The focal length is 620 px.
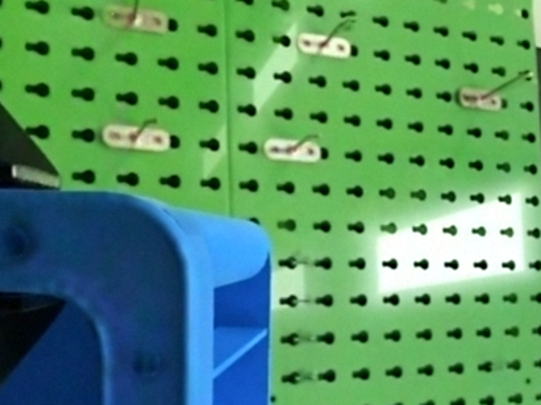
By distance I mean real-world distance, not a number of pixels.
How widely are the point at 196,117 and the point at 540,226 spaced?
0.544 meters

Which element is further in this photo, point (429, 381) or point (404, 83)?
point (404, 83)

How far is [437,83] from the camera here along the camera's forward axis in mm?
927

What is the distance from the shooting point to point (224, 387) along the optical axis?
0.211 meters

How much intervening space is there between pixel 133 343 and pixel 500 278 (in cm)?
86.2

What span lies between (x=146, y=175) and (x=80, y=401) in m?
0.561

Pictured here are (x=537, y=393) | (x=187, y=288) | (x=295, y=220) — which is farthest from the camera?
(x=537, y=393)

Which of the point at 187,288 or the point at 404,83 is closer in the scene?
the point at 187,288

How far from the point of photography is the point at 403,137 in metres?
0.891

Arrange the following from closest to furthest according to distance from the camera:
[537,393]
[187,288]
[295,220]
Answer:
[187,288]
[295,220]
[537,393]

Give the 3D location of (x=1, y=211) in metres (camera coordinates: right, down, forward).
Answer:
(-0.053, 0.002, 0.126)

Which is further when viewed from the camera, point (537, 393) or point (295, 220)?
point (537, 393)

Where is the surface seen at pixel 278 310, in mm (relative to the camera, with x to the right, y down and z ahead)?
(11, 142, 784)

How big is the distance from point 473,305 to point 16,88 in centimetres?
65.9

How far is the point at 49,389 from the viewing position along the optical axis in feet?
0.749

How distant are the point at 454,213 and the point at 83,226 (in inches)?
32.58

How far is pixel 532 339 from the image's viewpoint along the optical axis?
0.888 metres

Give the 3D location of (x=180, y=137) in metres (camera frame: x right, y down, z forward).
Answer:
(-0.110, -0.077, 0.794)

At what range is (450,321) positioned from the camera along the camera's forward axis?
0.854 m

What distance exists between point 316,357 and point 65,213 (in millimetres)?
699

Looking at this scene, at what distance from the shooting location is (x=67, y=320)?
22.9 centimetres

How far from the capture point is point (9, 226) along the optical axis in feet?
0.413

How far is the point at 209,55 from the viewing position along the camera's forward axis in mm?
828
